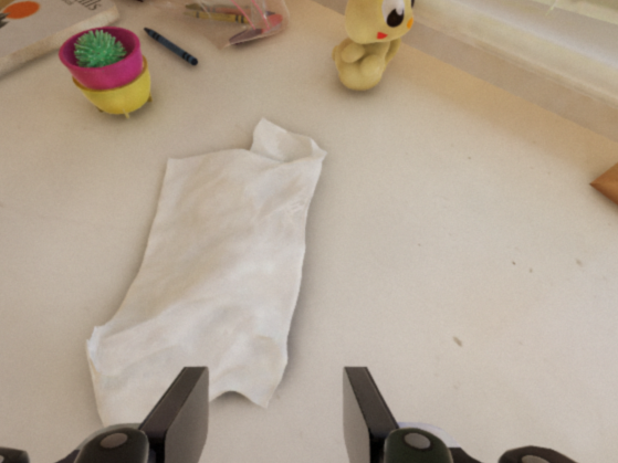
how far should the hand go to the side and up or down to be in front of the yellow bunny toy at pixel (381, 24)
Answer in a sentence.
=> Correction is 72 mm right and 206 mm up.
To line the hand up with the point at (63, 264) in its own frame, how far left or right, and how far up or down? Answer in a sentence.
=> Shift 144 mm left and 29 mm up.
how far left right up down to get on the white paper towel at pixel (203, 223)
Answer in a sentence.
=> That's 53 mm left and 56 mm up.
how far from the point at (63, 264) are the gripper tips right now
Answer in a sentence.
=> I estimate 186 mm.
